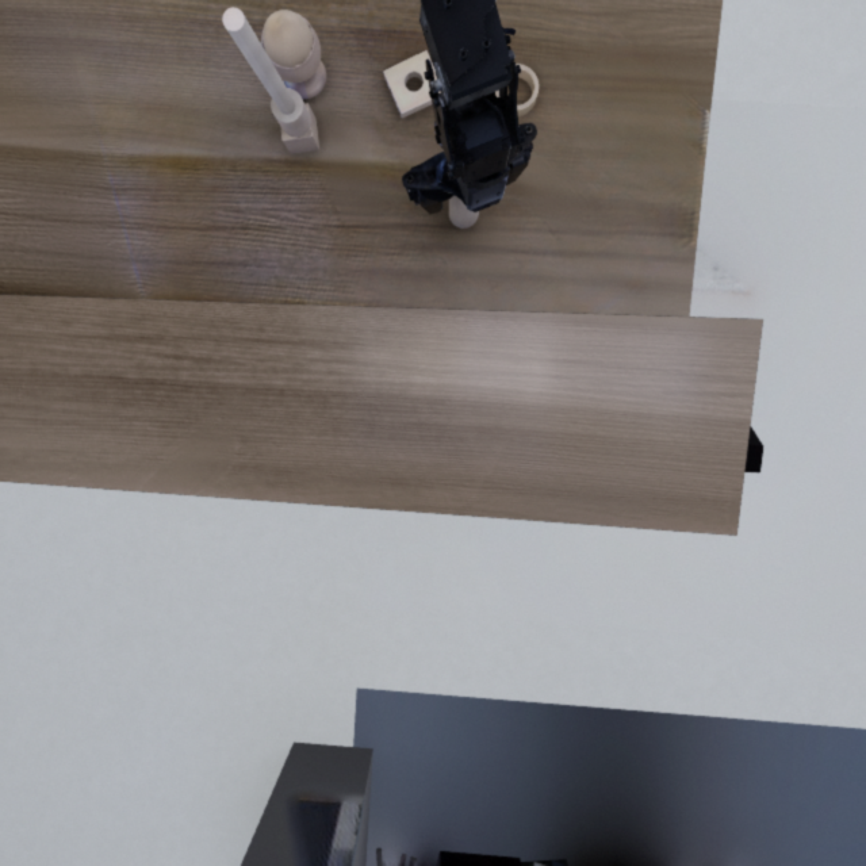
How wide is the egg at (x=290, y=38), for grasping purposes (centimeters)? approx. 4.1 cm
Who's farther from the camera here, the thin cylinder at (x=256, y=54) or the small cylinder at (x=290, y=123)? the small cylinder
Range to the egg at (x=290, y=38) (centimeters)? approx. 46.2 cm
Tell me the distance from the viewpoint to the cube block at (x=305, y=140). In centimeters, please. approx. 51.7 cm
